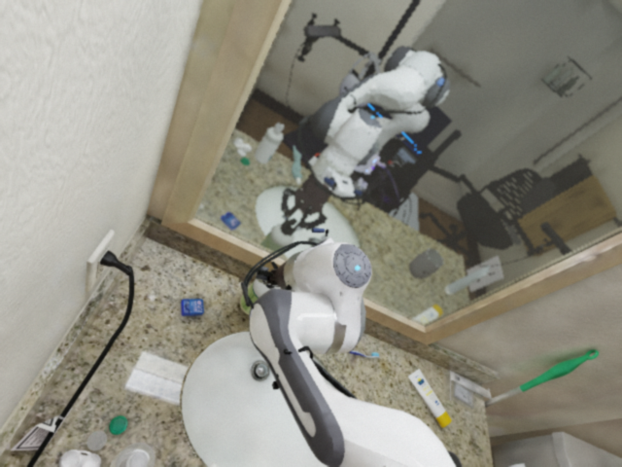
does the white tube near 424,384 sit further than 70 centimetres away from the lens Yes
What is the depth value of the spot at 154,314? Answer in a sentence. Seen from the camera, the spot at 154,314 lies at a depth of 82.9 centimetres.
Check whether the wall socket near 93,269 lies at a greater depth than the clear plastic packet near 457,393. No
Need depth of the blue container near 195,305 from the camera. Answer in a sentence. From the viewpoint of this photo, the blue container near 195,305 is 87.0 centimetres away.
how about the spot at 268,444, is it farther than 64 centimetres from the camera Yes
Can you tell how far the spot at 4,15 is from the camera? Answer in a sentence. Measured from the camera, the spot at 4,15 is 18.8 centimetres away.
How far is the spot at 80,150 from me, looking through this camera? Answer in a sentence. The distance between the lens and the spot at 80,150 is 35.3 centimetres.
